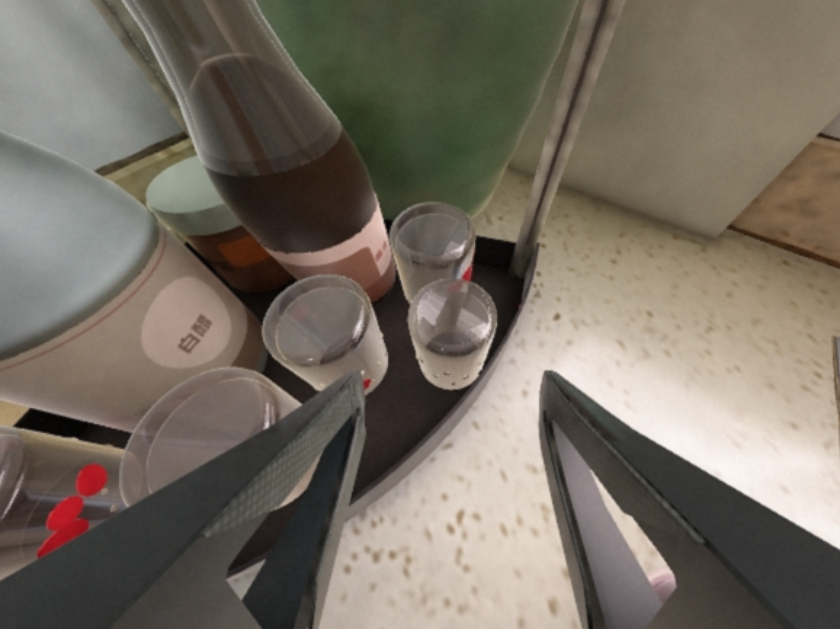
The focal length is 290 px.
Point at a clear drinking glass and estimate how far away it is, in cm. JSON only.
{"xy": [317, 310], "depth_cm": 14.6}
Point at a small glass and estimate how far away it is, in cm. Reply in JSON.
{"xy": [448, 307], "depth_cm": 15.4}
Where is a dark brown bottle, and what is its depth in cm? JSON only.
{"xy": [253, 99], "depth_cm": 8.7}
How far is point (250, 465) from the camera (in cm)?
5.2
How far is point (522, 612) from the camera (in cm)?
14.0
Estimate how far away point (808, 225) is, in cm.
25.7
